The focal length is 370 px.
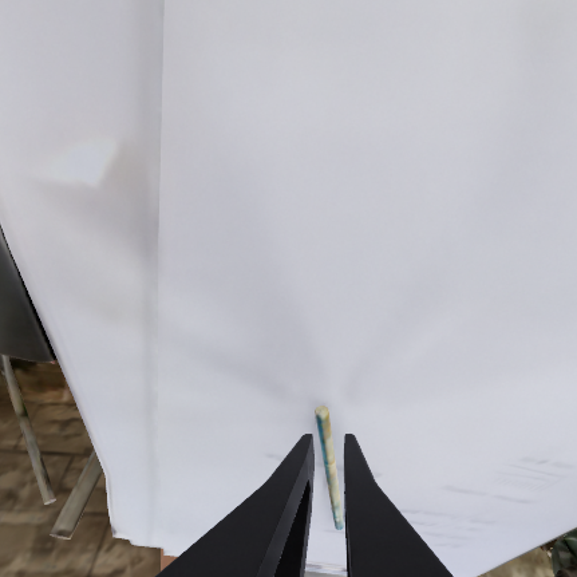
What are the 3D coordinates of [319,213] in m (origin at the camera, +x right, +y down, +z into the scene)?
(0.009, -0.016, 0.091)

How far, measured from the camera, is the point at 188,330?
117 millimetres

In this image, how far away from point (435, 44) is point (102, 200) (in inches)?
3.04

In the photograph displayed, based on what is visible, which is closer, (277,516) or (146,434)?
(277,516)

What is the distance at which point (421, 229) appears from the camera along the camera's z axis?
8.9cm

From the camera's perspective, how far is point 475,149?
0.255 ft

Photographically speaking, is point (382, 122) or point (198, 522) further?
point (198, 522)

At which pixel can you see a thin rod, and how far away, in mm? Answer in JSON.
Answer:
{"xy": [330, 465], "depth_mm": 143}

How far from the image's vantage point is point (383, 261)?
0.311 ft

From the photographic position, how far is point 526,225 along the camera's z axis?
8.3 centimetres

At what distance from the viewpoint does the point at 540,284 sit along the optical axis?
91 millimetres

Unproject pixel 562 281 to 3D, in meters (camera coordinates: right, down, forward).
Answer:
(0.073, -0.002, 0.089)

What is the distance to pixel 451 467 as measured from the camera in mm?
143

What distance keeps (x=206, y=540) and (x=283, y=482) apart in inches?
0.95

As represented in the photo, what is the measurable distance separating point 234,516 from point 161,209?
7.0 centimetres

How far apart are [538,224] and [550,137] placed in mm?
18

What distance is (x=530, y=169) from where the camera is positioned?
0.254 feet

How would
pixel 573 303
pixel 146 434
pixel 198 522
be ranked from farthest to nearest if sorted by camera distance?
1. pixel 198 522
2. pixel 146 434
3. pixel 573 303
